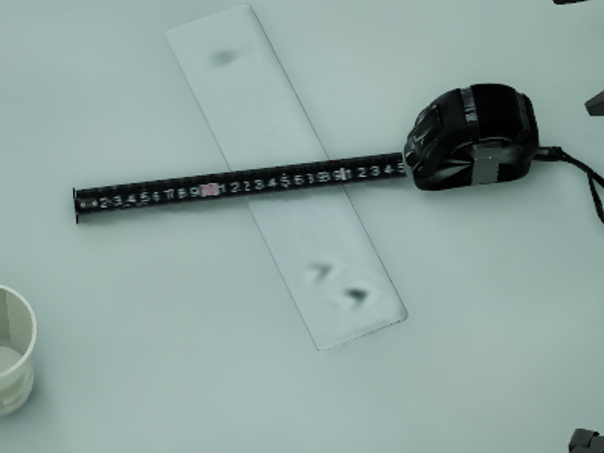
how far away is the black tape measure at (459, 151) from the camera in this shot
1.71 m
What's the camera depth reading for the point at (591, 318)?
1.70 m
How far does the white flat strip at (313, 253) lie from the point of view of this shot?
1.73 m
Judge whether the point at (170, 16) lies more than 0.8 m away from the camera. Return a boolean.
True
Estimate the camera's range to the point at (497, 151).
1.70 m
